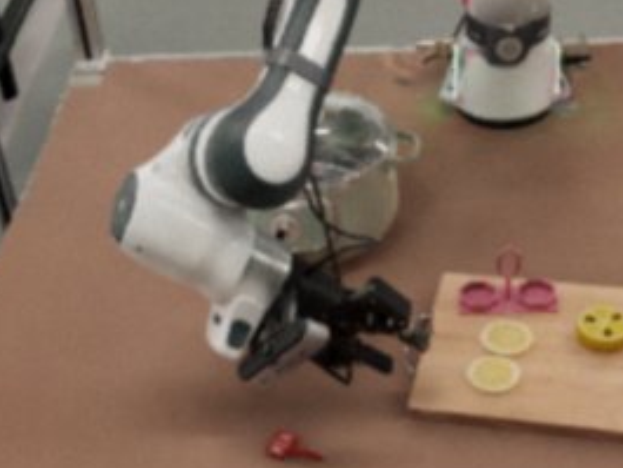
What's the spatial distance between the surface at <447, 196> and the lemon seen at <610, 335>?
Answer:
Around 1.2 feet.
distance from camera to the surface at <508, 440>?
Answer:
Around 4.5 feet.
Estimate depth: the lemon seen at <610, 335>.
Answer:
Around 4.7 feet.
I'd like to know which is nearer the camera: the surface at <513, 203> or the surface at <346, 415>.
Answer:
The surface at <346, 415>.
